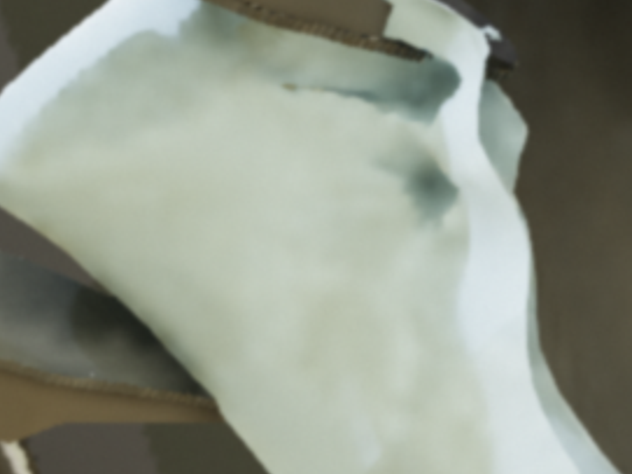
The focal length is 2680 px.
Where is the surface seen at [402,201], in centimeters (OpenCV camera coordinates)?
(1.0, -0.4, 31.5)

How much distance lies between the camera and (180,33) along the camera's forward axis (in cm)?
31.7

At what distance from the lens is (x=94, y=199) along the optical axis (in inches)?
12.72

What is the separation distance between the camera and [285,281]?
32.4 centimetres

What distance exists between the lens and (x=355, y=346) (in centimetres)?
32.2

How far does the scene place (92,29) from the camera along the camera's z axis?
0.327 metres

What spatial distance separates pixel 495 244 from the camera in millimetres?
305

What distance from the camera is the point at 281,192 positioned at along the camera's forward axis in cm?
31.9

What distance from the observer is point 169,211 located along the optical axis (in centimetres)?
32.3

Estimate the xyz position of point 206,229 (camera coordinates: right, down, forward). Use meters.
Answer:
(-0.013, -0.001, 0.324)

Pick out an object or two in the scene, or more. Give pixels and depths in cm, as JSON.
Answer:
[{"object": "cloth", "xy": [243, 253], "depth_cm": 32.4}]

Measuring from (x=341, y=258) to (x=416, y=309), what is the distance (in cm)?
1.2

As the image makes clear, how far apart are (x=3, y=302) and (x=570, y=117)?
0.310 metres
